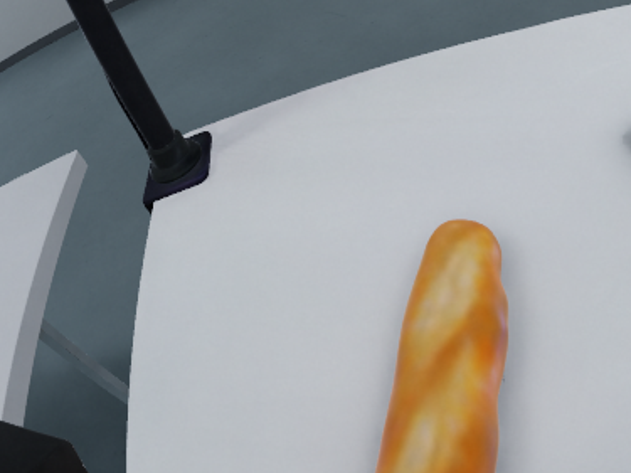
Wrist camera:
Query: At what distance from the camera does pixel column 561, row 223 appear in centimetres?
Result: 29.4 cm.
Query: From where this photo was taken, how far away is pixel column 93, row 352 in centimetres?
Result: 141.9 cm.
Query: What's the distance from my viewpoint to pixel column 121, row 228 in centimetres?
Result: 175.5 cm.
